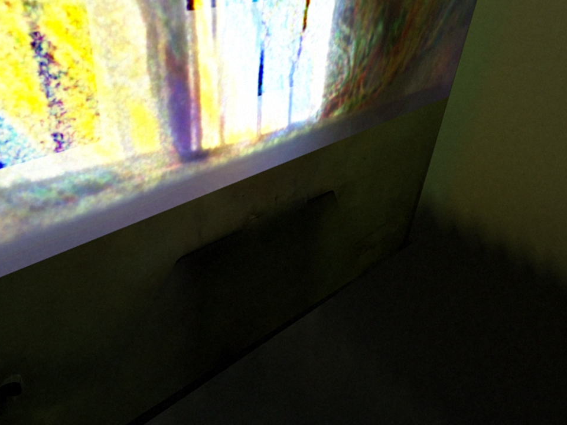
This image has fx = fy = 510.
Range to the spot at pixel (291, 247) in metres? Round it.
~2.2 metres

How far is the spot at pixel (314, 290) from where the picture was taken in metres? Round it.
~2.6 metres

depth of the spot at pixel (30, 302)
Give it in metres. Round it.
~1.4 metres

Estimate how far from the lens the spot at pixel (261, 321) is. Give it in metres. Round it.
~2.4 metres

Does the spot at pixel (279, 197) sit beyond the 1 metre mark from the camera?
yes

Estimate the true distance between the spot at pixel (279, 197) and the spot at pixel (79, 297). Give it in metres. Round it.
~0.8 metres

